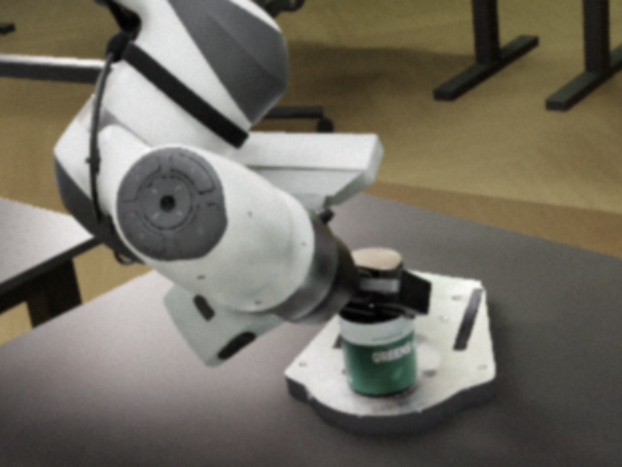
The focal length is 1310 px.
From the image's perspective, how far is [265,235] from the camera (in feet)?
2.683

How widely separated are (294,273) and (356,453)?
0.263 meters

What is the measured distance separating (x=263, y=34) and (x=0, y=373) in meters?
0.579

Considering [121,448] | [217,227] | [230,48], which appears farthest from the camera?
[121,448]

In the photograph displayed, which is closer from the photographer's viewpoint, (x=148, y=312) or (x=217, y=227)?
(x=217, y=227)

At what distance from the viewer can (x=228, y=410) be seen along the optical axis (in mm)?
1172

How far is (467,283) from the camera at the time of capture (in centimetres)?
129.8

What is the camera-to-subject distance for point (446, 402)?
3.614 ft

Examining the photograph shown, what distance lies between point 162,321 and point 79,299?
12.13 inches

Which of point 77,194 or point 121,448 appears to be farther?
point 121,448

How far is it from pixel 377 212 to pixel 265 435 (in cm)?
48.4

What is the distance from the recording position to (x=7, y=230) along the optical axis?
5.240 feet

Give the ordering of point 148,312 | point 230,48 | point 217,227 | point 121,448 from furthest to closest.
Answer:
1. point 148,312
2. point 121,448
3. point 230,48
4. point 217,227

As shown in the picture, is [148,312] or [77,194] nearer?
[77,194]

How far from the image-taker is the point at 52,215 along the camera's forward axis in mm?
1624

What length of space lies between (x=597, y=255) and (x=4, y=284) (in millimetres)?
647

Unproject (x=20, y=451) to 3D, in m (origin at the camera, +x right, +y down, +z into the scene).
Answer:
(-0.256, 0.192, 1.149)

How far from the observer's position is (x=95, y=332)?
1347mm

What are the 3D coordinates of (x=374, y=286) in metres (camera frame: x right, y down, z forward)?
(0.048, 0.040, 0.990)

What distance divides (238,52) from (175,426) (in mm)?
432

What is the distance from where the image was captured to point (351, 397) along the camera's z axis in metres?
1.122

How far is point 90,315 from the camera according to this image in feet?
4.550

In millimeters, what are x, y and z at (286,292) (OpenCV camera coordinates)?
(-17, 40, 881)
